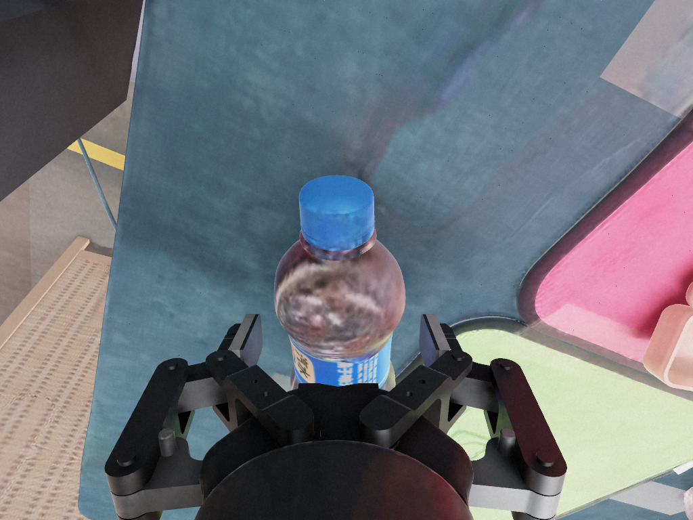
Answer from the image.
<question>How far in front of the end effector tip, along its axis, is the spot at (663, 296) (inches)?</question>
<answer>0.3 in</answer>
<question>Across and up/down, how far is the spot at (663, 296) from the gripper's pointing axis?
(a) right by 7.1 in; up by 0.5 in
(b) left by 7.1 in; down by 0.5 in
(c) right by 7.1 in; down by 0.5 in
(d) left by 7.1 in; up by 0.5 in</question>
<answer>(a) right by 7.1 in; up by 0.5 in</answer>
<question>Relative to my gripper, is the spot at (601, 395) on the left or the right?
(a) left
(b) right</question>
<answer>(b) right</answer>
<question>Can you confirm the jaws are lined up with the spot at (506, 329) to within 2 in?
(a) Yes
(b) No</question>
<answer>(b) No</answer>
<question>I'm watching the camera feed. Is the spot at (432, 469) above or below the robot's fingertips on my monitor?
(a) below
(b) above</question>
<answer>(a) below</answer>
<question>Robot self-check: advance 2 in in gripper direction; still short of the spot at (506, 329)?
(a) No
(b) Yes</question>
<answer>(a) No</answer>
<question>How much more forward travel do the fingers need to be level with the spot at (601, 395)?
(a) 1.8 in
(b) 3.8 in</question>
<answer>(a) 1.8 in</answer>
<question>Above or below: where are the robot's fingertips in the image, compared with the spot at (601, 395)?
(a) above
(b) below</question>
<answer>(a) above</answer>
